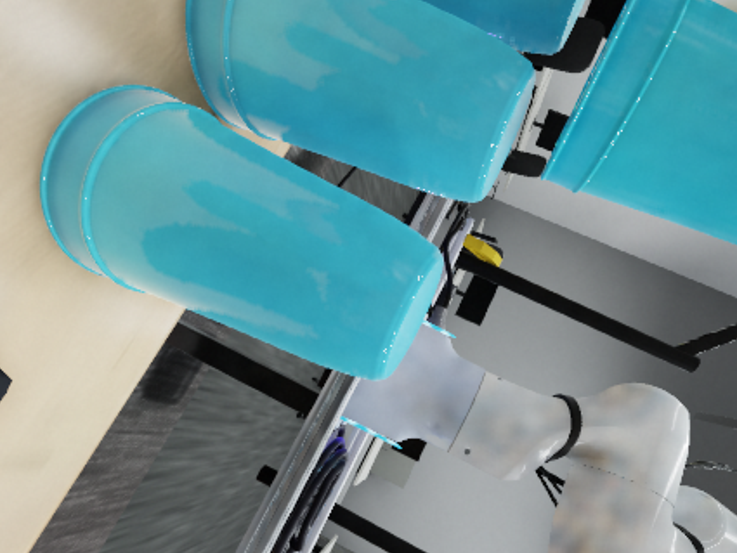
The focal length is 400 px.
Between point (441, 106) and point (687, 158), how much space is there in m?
0.085

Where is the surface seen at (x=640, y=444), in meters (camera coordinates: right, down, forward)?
(0.294, 0.182, 0.358)

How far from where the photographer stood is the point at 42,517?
18.8 centimetres

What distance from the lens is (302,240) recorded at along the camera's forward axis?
0.124 m

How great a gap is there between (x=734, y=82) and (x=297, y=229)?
14.1 centimetres

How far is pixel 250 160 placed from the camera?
0.141 meters

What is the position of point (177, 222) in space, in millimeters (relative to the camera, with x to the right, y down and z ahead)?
(-53, -12, 132)

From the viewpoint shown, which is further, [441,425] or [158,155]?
[441,425]

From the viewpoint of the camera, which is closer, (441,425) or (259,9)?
(259,9)

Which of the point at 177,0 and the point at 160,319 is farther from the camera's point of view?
the point at 160,319

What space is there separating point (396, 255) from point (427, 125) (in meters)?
0.052

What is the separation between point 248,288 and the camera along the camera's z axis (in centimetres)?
12.8

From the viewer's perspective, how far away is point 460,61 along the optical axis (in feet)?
0.466

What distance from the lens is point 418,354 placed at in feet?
1.426

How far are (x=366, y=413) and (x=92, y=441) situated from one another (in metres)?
0.286

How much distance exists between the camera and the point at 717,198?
0.131 m

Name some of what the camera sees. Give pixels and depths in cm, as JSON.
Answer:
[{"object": "light blue cup", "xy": [675, 151], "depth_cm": 12.9}]

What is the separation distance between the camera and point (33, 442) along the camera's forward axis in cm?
17.2
